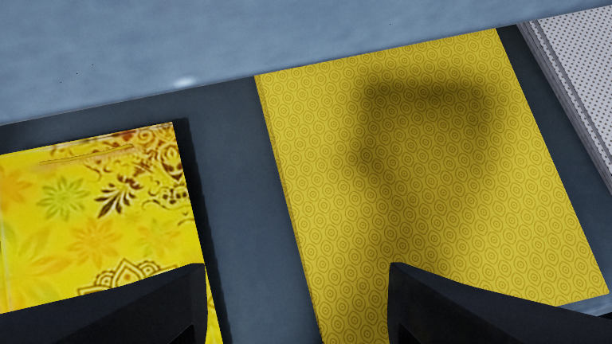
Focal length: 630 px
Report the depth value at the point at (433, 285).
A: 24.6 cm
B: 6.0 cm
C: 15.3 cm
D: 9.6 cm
D

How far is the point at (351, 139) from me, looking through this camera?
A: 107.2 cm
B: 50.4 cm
B

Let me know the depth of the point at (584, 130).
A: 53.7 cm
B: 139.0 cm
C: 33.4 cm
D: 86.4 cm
A

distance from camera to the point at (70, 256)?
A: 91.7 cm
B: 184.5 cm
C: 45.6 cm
C

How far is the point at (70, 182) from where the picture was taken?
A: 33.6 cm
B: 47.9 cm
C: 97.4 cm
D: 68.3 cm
B

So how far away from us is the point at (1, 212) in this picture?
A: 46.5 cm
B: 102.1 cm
A

